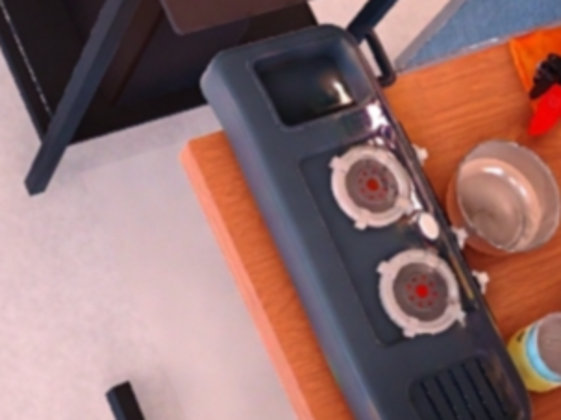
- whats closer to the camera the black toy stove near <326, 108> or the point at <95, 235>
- The black toy stove near <326, 108>.
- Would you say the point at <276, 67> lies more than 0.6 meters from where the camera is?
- Yes.
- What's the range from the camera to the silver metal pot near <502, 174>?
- 1.33 meters.
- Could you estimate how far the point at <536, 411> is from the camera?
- 1.25 meters.
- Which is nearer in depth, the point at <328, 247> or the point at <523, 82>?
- The point at <328, 247>.
